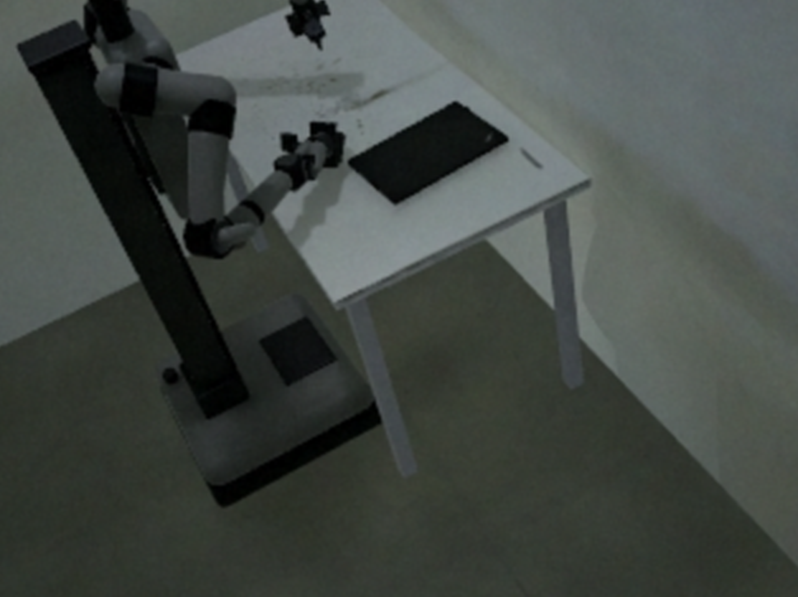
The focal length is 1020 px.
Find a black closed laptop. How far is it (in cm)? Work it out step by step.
Pixel: (392, 161)
Endpoints: (371, 182), (484, 120)
Size in pixels = sqrt((484 - 371)^2 + (182 - 120)^2) = 129 px
True size: about 30.8 cm
Depth = focal length * true size / size in pixels = 1020 * 30.8 / 129 = 243.5 cm
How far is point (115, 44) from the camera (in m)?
1.962
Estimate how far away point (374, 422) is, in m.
2.641
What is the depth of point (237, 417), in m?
2.588
